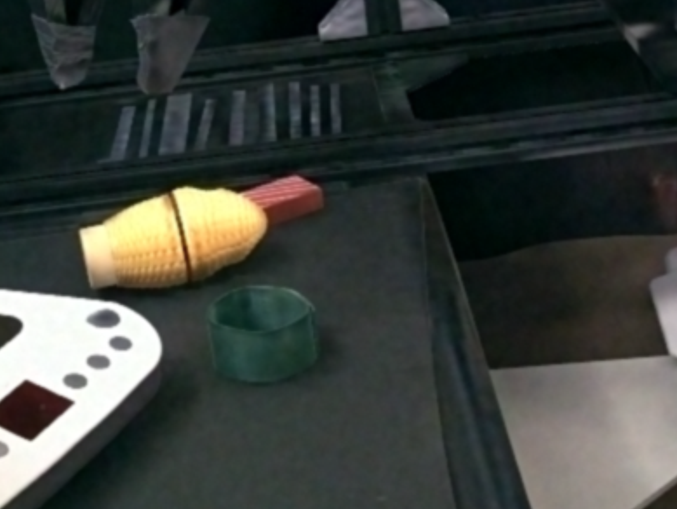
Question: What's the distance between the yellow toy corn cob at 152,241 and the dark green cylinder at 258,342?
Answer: approximately 99 millimetres

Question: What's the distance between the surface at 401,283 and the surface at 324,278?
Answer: approximately 35 millimetres

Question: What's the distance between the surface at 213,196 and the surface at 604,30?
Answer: approximately 345 millimetres

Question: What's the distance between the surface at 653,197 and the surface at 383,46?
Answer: approximately 219 millimetres

